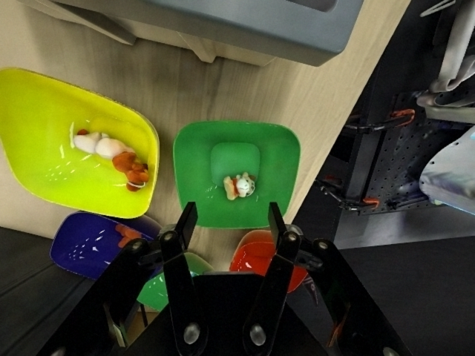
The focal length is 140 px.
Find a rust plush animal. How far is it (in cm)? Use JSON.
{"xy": [138, 172], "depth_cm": 25.7}
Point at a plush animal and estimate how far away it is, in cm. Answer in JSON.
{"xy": [241, 182], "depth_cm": 29.5}
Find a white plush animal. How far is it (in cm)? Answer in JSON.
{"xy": [113, 149], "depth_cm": 25.0}
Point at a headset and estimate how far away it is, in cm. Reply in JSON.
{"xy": [449, 24], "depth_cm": 21.8}
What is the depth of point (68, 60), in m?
0.23
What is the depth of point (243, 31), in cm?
9.6
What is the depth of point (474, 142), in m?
0.28
